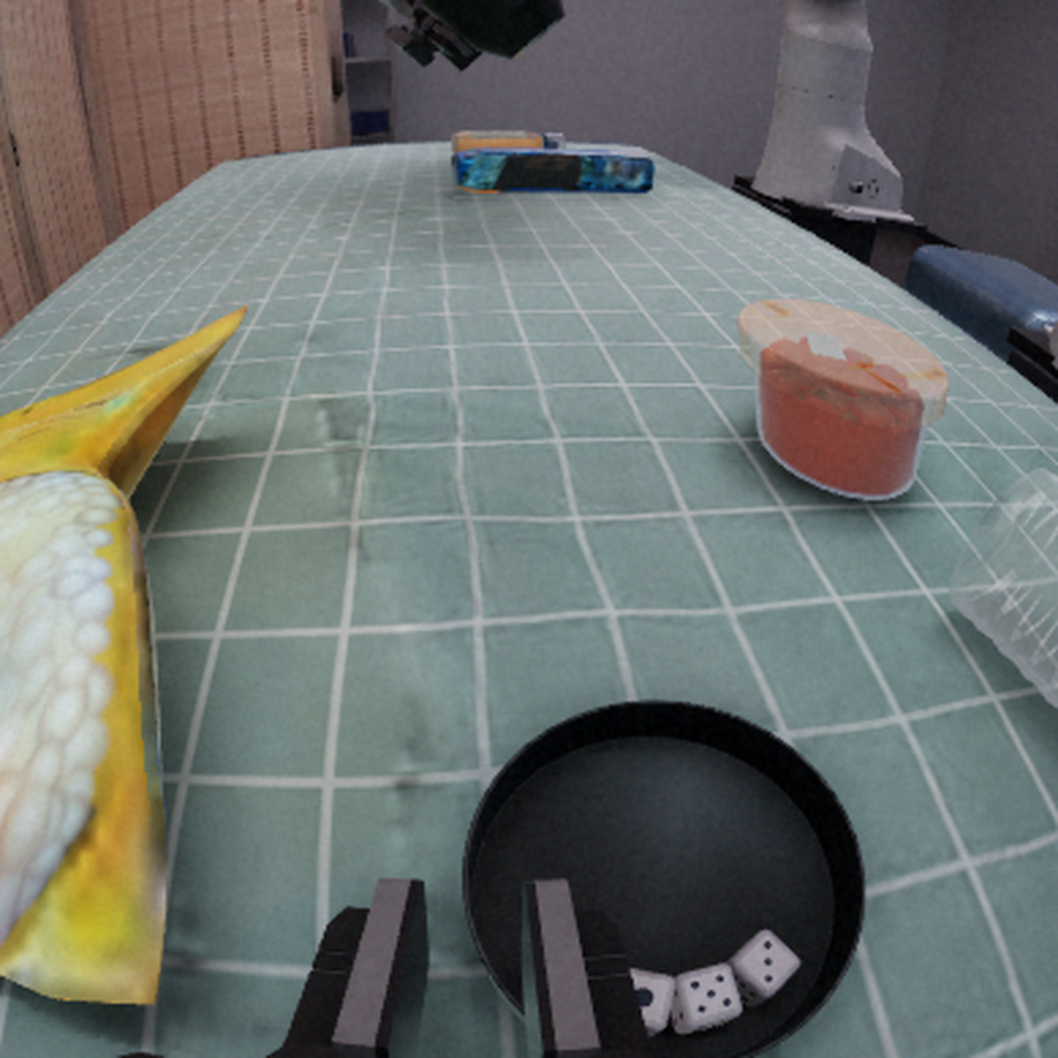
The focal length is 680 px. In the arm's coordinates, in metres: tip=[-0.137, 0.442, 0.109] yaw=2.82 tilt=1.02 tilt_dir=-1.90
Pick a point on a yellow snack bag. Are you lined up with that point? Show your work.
Yellow snack bag: pixel (9, 817)
Where the gripper would land if lowered vertically: (476, 990)
Offset right in the picture: about -0.089 m
Offset up in the picture: about 0.012 m
Picture right, in the arm's axes = (cos(yaw), sin(yaw)) = (cos(2.82), sin(2.82)) = (-0.949, 0.316)
Picture up, in the arm's axes = (-sin(yaw), cos(yaw)) = (-0.316, -0.949)
Move = offset right * picture right + offset up * picture up = -0.089 * (-0.949, 0.316) + 0.012 * (-0.316, -0.949) = (0.081, -0.040) m
New position = tip + move = (-0.137, 0.442) + (0.081, -0.040) = (-0.056, 0.402) m
Length of the move = sqrt(0.081^2 + (-0.040)^2) = 0.090 m
Lined up (within 0.02 m)? 0.090 >= 0.02, so no
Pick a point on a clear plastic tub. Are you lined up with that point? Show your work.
Clear plastic tub: pixel (858, 447)
Where the gripper would land if lowered vertically: (476, 990)
Offset right in the picture: about 0.134 m
Offset up in the picture: about 0.158 m
Picture right, in the arm's axes = (cos(yaw), sin(yaw)) = (cos(2.82), sin(2.82)) = (-0.949, 0.316)
Picture up, in the arm's axes = (-sin(yaw), cos(yaw)) = (-0.316, -0.949)
Move = offset right * picture right + offset up * picture up = 0.134 * (-0.949, 0.316) + 0.158 * (-0.316, -0.949) = (-0.177, -0.108) m
New position = tip + move = (-0.137, 0.442) + (-0.177, -0.108) = (-0.314, 0.334) m
Length of the move = sqrt((-0.177)^2 + (-0.108)^2) = 0.207 m
Lined up (within 0.02 m)? 0.207 >= 0.02, so no
